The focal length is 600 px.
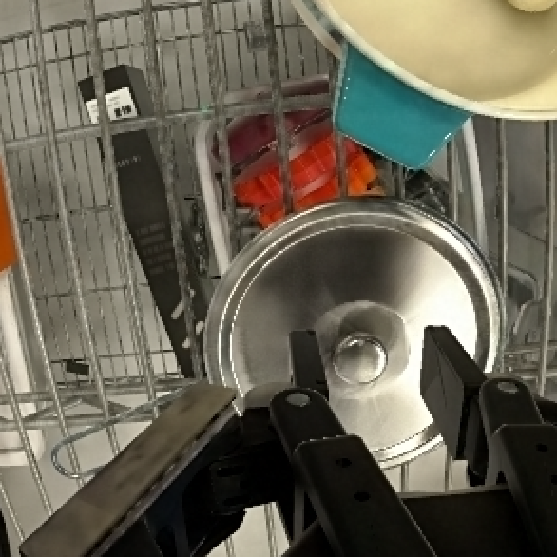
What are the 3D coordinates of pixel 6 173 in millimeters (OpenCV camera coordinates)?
(-97, -39, 198)

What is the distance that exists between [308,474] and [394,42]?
0.151m

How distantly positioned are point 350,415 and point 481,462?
7.4 centimetres

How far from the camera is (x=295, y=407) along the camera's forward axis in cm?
11.8

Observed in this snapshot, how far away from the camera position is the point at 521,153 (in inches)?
26.41

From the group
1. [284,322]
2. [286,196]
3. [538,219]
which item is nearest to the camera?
[284,322]

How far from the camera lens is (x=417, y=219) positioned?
0.575ft

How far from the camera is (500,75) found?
0.191 m

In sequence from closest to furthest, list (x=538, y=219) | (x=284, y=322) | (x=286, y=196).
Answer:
(x=284, y=322)
(x=286, y=196)
(x=538, y=219)

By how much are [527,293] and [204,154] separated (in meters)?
0.412

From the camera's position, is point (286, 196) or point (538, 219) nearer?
point (286, 196)

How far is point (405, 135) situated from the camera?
0.146 m

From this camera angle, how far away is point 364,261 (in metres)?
0.180

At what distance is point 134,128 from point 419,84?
0.344ft

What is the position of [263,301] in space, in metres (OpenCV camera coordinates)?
(-0.005, 0.007, 0.183)

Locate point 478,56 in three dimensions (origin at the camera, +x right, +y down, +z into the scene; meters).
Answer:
(0.069, -0.078, 0.189)

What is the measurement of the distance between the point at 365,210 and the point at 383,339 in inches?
1.66

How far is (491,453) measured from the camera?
0.346 feet

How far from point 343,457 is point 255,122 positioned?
0.469 metres

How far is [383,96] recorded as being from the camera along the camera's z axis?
14.3 centimetres

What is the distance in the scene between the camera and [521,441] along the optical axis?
9.5 centimetres

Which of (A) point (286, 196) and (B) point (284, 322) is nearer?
(B) point (284, 322)
